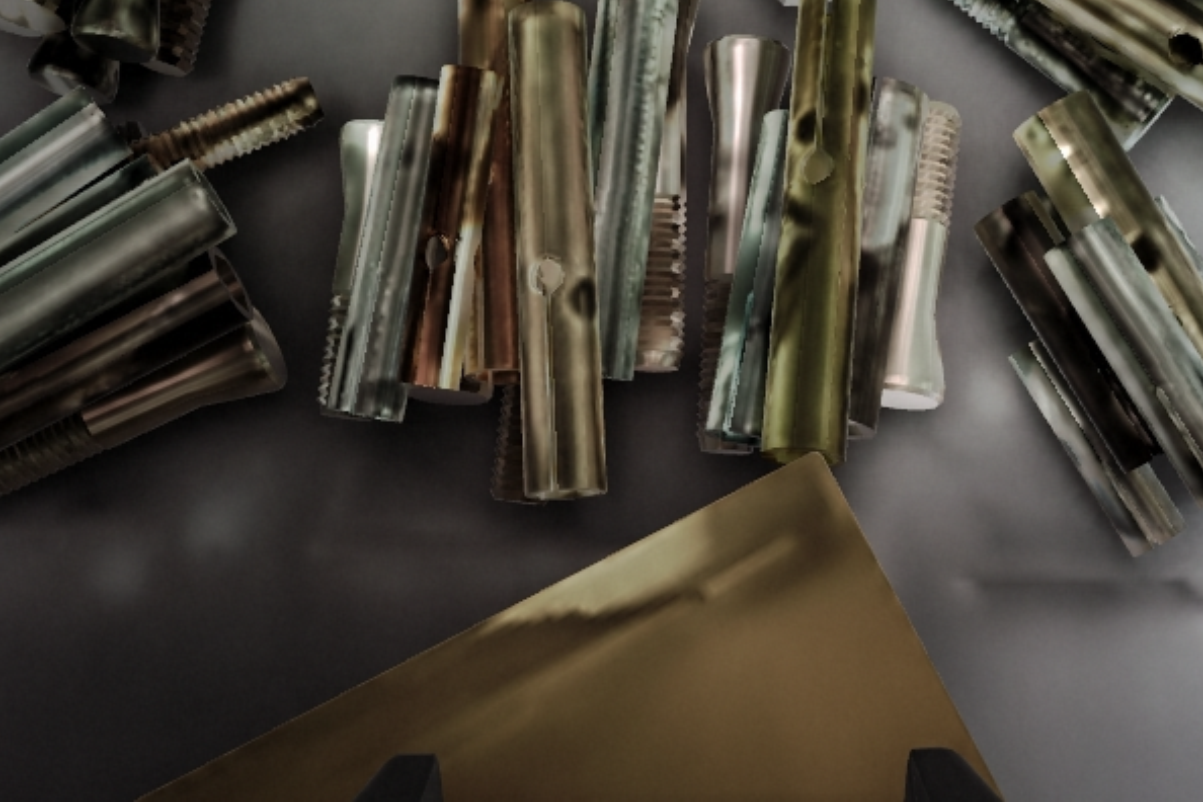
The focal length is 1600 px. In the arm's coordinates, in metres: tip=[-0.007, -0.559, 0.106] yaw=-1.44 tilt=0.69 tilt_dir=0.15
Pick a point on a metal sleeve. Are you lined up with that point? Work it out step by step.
Metal sleeve: pixel (1120, 321)
Where the gripper would land if lowered vertically: (677, 773)
Offset right in the picture ~ 0.052 m
Offset up in the picture ~ 0.048 m
Picture right, in the arm's axes = (cos(yaw), sin(yaw)) = (cos(-1.44), sin(-1.44)) = (0.130, -0.991)
Picture up, in the arm's axes = (-sin(yaw), cos(yaw)) = (0.991, 0.130)
Move = offset right * picture right + offset up * picture up = 0.052 * (0.130, -0.991) + 0.048 * (0.991, 0.130) = (0.054, -0.045) m
New position = tip + move = (-0.007, -0.559) + (0.054, -0.045) = (0.047, -0.604) m
Distance to move = sqrt(0.054**2 + (-0.045)**2) = 0.070 m
Lined up (within 0.02 m)? 0.070 >= 0.02, so no
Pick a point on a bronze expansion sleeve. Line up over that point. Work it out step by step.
Bronze expansion sleeve: pixel (572, 408)
Where the gripper would land if lowered vertically: (677, 773)
Offset right in the picture ~ -0.011 m
Offset up in the picture ~ 0.038 m
Picture right, in the arm's axes = (cos(yaw), sin(yaw)) = (cos(-1.44), sin(-1.44)) = (0.130, -0.991)
Picture up, in the arm's axes = (-sin(yaw), cos(yaw)) = (0.991, 0.130)
Move = offset right * picture right + offset up * picture up = -0.011 * (0.130, -0.991) + 0.038 * (0.991, 0.130) = (0.036, 0.016) m
New position = tip + move = (-0.007, -0.559) + (0.036, 0.016) = (0.029, -0.543) m
Distance to move = sqrt(0.036**2 + 0.016**2) = 0.039 m
Lined up already (within 0.02 m)? 0.039 >= 0.02, so no
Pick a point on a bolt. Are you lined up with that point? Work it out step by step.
Bolt: pixel (96, 27)
Where the gripper would land if lowered vertically: (677, 773)
Offset right in the picture ~ -0.070 m
Offset up in the picture ~ 0.087 m
Picture right, in the arm's axes = (cos(yaw), sin(yaw)) = (cos(-1.44), sin(-1.44)) = (0.130, -0.991)
Picture up, in the arm's axes = (-sin(yaw), cos(yaw)) = (0.991, 0.130)
Move = offset right * picture right + offset up * picture up = -0.070 * (0.130, -0.991) + 0.087 * (0.991, 0.130) = (0.077, 0.081) m
New position = tip + move = (-0.007, -0.559) + (0.077, 0.081) = (0.070, -0.478) m
Distance to move = sqrt(0.077**2 + 0.081**2) = 0.112 m
Lined up (within 0.02 m)? 0.112 >= 0.02, so no
